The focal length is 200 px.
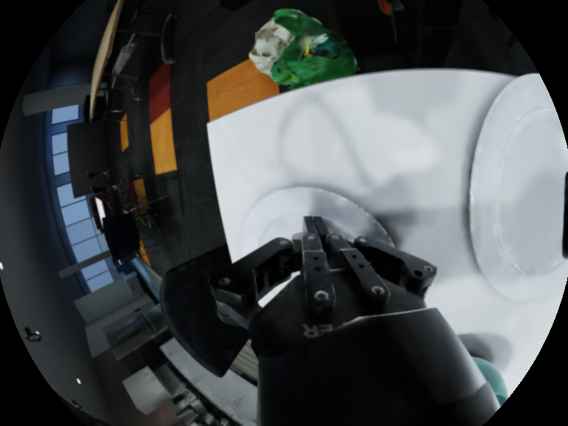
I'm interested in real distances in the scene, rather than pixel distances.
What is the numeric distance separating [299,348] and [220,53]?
5.113 ft

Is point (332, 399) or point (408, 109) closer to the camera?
point (332, 399)

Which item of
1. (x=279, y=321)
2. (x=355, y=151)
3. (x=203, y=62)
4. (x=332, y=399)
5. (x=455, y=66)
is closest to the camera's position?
(x=332, y=399)

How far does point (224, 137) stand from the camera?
21.9cm

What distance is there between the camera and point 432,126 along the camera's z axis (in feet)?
0.350

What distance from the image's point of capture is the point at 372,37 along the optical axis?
0.573m

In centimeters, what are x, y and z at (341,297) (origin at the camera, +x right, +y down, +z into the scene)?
(2.5, 3.8, 8.1)

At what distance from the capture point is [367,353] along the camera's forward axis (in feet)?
0.110

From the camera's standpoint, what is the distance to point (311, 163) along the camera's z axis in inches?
6.70

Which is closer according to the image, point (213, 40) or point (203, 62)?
point (213, 40)

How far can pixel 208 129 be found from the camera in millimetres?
231

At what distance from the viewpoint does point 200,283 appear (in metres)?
0.506

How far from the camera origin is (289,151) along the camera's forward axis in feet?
0.586

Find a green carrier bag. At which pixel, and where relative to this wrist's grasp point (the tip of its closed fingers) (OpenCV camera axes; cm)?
(308, 50), offset (6.4, -58.9, 37.0)

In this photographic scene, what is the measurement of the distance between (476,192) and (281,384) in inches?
6.07

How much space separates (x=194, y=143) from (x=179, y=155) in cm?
30.2

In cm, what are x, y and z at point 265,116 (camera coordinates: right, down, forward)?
(-1.9, -9.5, 18.1)

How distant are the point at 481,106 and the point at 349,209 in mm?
137
